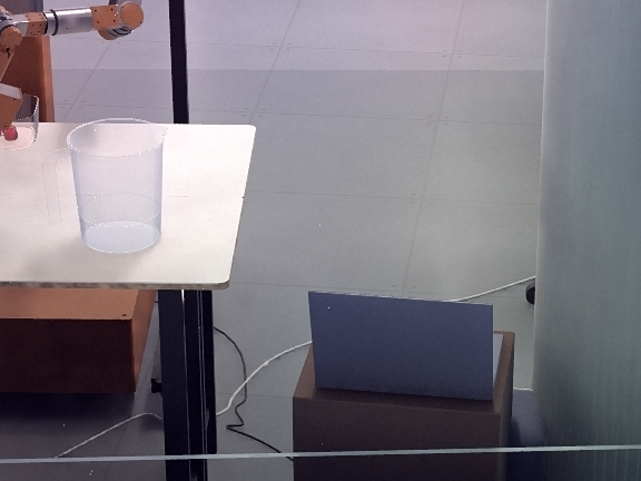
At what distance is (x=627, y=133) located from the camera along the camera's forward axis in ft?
13.90

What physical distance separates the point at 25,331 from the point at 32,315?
42mm

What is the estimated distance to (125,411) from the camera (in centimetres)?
532.7

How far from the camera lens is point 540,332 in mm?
4696

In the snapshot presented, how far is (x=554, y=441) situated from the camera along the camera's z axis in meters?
4.70

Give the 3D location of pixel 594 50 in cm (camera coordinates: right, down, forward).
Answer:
(53.7, -37.2, 423.7)

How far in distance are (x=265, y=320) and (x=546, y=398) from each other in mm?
1233

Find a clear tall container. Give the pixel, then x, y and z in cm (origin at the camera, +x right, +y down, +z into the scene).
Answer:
[120,200], at (-39.6, -7.8, 429.0)

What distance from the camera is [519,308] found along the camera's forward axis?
579.4 cm

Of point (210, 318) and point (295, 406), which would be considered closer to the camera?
point (295, 406)

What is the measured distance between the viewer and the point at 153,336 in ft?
18.60

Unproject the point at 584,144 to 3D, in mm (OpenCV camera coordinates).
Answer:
(530, -193, 4338)

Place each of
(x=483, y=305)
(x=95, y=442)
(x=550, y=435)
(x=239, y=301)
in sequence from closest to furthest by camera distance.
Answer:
(x=483, y=305)
(x=550, y=435)
(x=95, y=442)
(x=239, y=301)

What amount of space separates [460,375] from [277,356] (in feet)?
4.20

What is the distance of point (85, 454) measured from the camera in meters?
5.15

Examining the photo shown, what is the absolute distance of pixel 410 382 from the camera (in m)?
4.38

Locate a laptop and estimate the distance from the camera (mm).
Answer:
(432, 363), 4326 mm

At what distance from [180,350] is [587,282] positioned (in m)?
0.84
